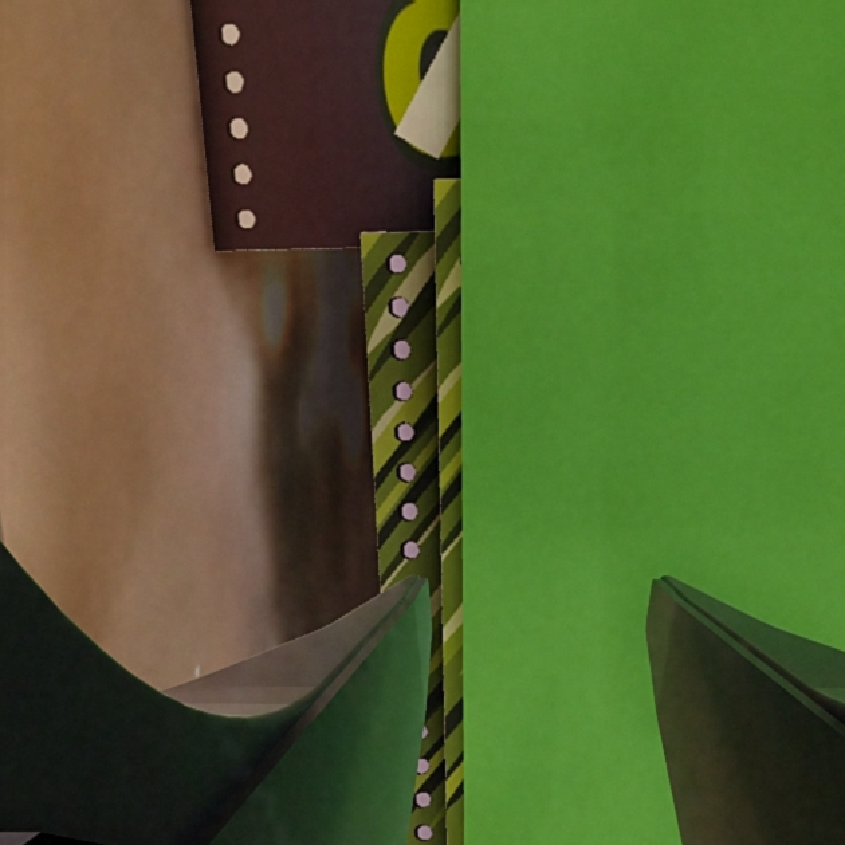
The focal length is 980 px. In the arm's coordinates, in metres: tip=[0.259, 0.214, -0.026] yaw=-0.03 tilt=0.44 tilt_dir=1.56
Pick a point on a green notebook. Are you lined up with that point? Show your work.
Green notebook: at (447, 256)
Where the gripper would land: (535, 507)
Error right in the picture: about -0.014 m
Error up in the picture: about 0.044 m
Picture right, in the arm's axes = (cos(yaw), sin(yaw)) = (cos(-0.03), sin(-0.03)) = (1.000, -0.030)
Picture up, in the arm's axes = (-sin(yaw), cos(yaw)) = (0.030, 1.000)
Move = error right * picture right + error up * picture up = -0.014 * (1.000, -0.030) + 0.044 * (0.030, 1.000) = (-0.013, 0.044) m
New position = tip + move = (0.259, 0.214) + (-0.013, 0.044) = (0.246, 0.258) m
Distance to move = sqrt((-0.013)^2 + 0.044^2) = 0.046 m
Lined up (within 0.02 m)? 0.046 >= 0.02, so no
